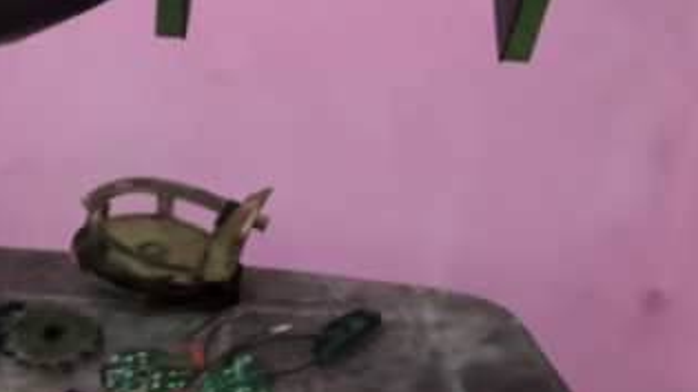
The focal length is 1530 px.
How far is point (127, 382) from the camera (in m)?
0.914
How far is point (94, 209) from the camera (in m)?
0.997
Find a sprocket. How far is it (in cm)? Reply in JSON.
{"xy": [72, 346], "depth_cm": 94.2}
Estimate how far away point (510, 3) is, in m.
0.417
